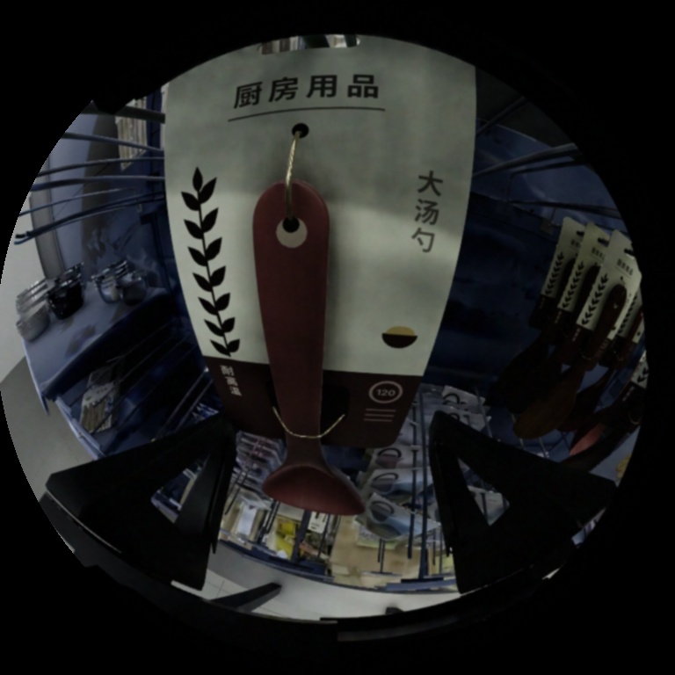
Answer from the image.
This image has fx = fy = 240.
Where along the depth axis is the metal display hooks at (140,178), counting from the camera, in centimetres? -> 13.5
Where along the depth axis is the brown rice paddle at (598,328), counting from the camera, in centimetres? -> 11.8
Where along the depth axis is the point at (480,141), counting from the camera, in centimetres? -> 19.9
